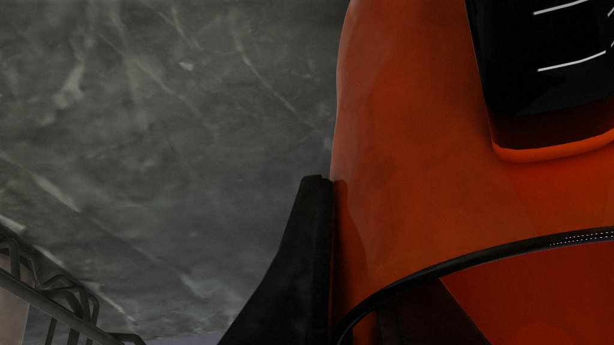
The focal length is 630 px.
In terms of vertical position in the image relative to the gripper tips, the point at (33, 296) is further down.
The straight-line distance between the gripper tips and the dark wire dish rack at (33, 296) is 16.1cm.
